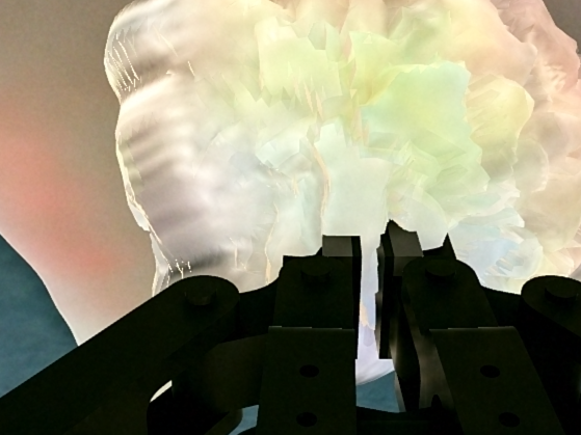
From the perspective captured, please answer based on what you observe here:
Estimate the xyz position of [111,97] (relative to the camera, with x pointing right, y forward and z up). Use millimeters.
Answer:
(-53, 261, 35)

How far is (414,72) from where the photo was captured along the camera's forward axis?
155 mm

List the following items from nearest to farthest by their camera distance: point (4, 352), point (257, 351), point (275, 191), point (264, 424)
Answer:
point (264, 424) → point (257, 351) → point (275, 191) → point (4, 352)

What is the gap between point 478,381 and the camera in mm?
114

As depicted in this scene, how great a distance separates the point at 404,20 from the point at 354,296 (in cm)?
5.0

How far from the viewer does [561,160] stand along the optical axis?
174mm

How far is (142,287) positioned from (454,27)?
0.189 meters

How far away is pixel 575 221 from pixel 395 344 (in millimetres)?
52

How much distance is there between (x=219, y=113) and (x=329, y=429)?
73mm

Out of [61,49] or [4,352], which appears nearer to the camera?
[61,49]

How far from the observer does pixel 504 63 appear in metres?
0.163

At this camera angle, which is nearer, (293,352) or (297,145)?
(293,352)

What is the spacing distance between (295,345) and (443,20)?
0.070 meters

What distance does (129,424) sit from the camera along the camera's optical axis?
124 mm

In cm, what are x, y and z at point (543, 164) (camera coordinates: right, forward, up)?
(4.7, 16.7, 1.0)

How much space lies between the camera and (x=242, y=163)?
0.162 metres

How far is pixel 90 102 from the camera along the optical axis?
10.31 inches

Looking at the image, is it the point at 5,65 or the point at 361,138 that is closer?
the point at 361,138

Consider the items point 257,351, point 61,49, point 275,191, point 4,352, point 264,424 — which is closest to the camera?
point 264,424

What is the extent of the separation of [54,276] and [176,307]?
20.3 cm

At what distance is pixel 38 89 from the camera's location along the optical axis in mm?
259

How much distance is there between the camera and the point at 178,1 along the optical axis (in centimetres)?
16.2

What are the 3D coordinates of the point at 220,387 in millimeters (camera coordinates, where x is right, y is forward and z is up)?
(-11, 141, -27)
